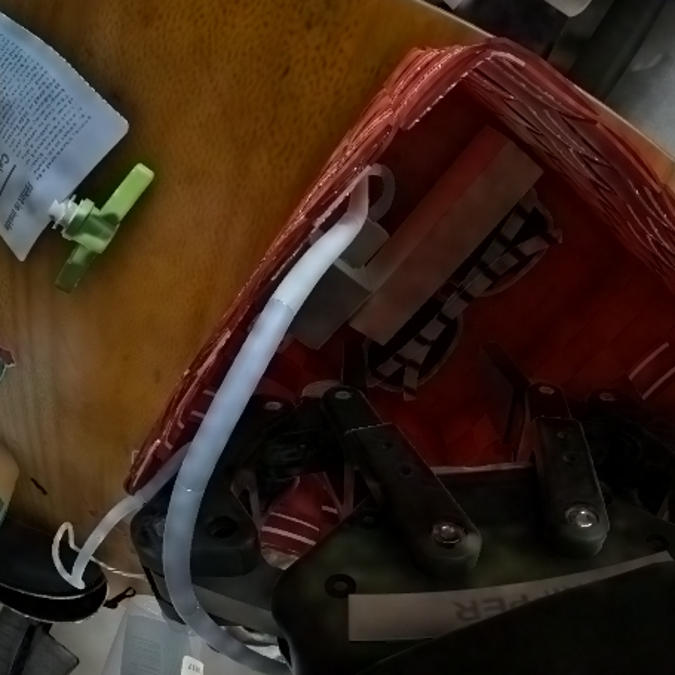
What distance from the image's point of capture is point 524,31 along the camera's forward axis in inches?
20.07

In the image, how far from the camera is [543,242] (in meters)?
0.139

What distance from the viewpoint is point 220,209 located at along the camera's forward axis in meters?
0.151

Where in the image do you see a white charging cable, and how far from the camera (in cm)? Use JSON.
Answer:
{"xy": [209, 436], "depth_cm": 4.6}

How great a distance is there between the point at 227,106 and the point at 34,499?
336mm

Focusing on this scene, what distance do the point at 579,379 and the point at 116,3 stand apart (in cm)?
21.1

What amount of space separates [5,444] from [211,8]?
299 millimetres

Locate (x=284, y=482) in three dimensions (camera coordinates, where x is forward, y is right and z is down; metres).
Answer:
(0.119, -0.015, 0.040)

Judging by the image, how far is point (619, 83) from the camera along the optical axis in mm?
618

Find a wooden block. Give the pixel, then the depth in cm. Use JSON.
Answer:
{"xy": [494, 156], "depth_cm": 11.0}

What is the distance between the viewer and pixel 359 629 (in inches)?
2.23

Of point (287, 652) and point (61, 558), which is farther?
point (61, 558)

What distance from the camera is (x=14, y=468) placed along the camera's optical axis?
0.257 m

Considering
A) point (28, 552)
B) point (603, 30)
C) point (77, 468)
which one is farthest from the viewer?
point (603, 30)

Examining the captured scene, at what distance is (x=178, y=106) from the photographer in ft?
0.424

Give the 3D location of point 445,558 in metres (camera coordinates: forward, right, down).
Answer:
(0.064, 0.017, 0.035)

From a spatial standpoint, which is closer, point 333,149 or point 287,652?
point 287,652

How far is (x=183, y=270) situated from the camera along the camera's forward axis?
0.166m

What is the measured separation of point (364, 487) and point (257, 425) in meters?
0.029
